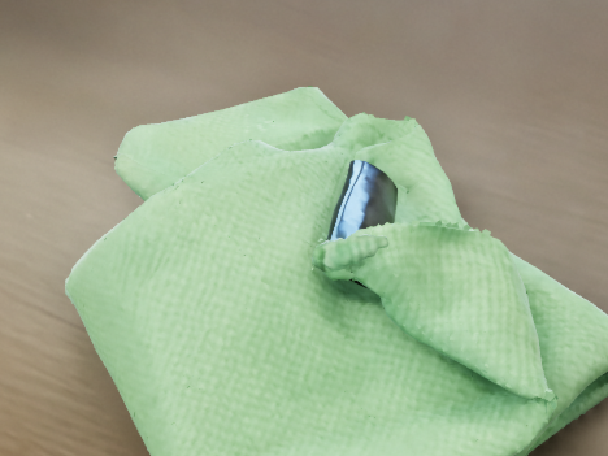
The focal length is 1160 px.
- I'm trying to tell which is farther from the camera, the point at (603, 82) or the green towel at (360, 279).
= point at (603, 82)
- Judge whether the point at (512, 237) lies more than 70 cm away from the camera.
= no
- Checking: how far is the point at (574, 426) from the green towel at (360, 279) (centimetres)?
= 7.1
- How far away from the viewer does the point at (328, 173) sit (centimetres)?
= 27.5
